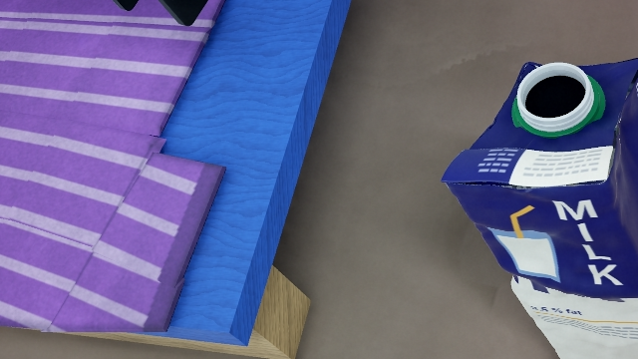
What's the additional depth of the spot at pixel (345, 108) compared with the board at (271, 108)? The front-to-back separation from the board at (271, 108) back to the spot at pixel (345, 108) is 11.4 centimetres.
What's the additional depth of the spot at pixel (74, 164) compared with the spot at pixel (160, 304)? The front-to-back separation from the spot at pixel (160, 304) back to the spot at pixel (74, 164) is 8.5 centimetres.
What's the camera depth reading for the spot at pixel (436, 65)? The spot at pixel (436, 65) lies at roughly 70.3 centimetres from the camera.
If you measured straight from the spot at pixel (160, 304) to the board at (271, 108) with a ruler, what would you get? The Euclidean distance from the spot at pixel (160, 304) to the board at (271, 108) measures 12.9 centimetres.
